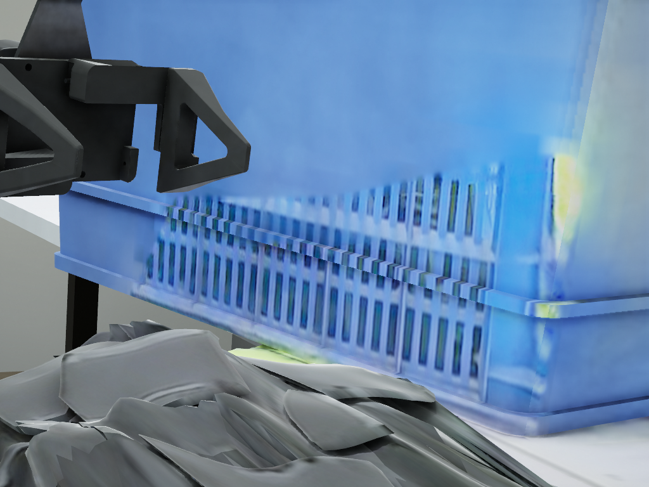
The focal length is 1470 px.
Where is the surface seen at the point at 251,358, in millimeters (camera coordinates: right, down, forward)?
(-30, 46, 594)

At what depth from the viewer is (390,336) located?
3.176 feet

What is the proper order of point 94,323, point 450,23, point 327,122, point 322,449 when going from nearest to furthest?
point 322,449
point 450,23
point 327,122
point 94,323

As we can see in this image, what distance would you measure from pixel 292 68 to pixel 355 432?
0.554 metres

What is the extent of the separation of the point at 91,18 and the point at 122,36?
5.4 cm

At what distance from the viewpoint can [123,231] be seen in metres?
1.234

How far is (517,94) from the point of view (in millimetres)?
869

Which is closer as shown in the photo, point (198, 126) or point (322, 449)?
point (322, 449)

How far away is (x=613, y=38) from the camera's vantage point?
2.721ft

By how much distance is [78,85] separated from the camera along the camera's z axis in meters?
0.760

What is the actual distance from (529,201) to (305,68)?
0.233 meters

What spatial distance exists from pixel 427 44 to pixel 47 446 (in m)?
0.513

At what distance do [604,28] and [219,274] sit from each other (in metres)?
0.407

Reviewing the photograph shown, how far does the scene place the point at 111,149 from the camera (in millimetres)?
803

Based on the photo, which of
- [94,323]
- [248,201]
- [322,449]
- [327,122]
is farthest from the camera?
[94,323]

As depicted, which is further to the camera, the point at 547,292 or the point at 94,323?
the point at 94,323

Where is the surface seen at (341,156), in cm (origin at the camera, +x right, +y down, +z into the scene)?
(1.1, -5.9, 100.1)

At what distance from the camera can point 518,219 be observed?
2.862 feet

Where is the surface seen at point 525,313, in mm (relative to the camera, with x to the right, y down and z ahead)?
(118, 41, 864)

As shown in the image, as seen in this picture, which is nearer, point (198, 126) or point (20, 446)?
point (20, 446)

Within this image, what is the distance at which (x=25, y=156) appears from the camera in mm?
745

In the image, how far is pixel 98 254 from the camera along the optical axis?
126.9cm

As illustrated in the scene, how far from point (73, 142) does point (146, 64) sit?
532 mm
